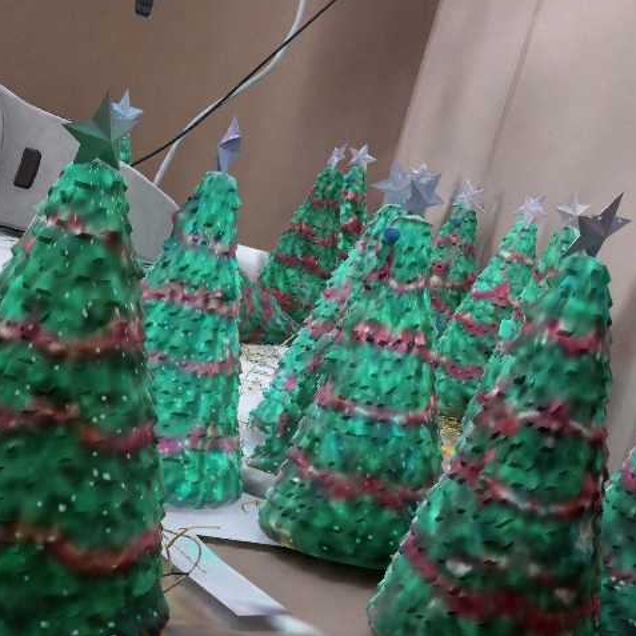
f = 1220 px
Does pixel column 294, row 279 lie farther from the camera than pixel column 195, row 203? yes
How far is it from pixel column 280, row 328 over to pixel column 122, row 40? around 82.1 centimetres
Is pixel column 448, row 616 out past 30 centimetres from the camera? yes
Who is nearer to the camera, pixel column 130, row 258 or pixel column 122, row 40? pixel column 130, row 258
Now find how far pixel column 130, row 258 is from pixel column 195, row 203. around 21.8 centimetres
